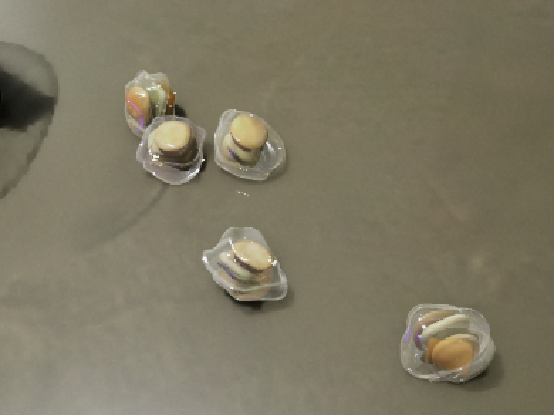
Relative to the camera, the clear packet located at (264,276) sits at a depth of 16.2 inches.
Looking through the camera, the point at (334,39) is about 22.9 inches away.
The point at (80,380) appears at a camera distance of 15.9 inches.
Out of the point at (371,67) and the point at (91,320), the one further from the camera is the point at (371,67).
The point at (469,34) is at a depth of 22.6 inches.
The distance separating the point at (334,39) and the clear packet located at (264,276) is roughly 9.5 inches.
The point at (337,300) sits 16.9 inches from the camera.
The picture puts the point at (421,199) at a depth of 18.7 inches.
